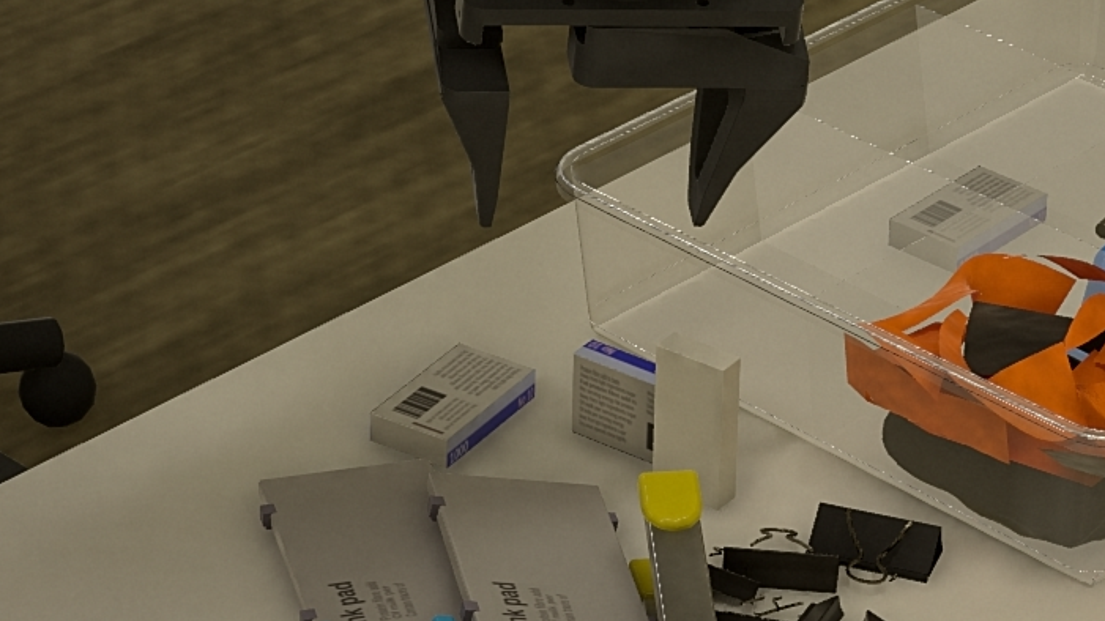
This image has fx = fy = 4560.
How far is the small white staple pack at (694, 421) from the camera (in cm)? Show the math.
True size ≈ 2.8 cm
Endpoints: (654, 420), (737, 423)
Size in the image = √((737 - 654)² + (423 - 420)²) = 83 px
Distance = focal length · true size / size in the image = 4560 · 2.8 / 83 = 153.8 cm
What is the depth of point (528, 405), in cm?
151.3
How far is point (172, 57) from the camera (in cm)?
333.0
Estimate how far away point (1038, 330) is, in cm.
146.9
